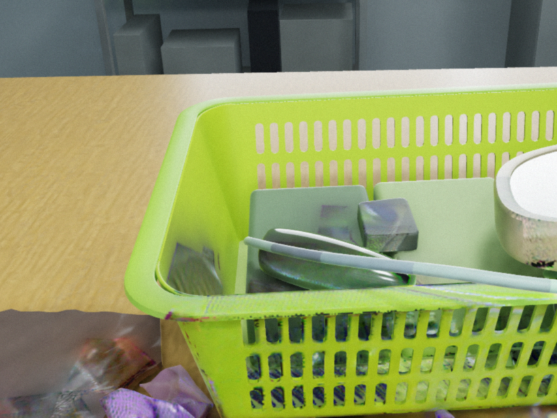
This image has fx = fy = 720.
camera to the green plastic basket at pixel [209, 140] longer than camera to the small grey block at pixel [390, 230]? True or false?
=> True.
More than 24 cm between the camera and the surface at [405, 238]? True or false?
=> True.
depth of the surface at [509, 218]
Answer in cm.
=> 23.4 cm.
Along the viewing direction, how far away is the surface at [448, 362] in cm?
=> 31.1 cm.
Say the depth of the surface at [507, 274]. Answer in cm.
=> 19.7 cm.
What's the distance to the surface at [482, 186] from the camera position in cm?
=> 37.4 cm.
the camera and the surface at [548, 351] less than 62 cm apart? True or false?
=> True.
In this image, is the surface at [289, 262] over 10 cm away from the camera? True or false?
=> True.
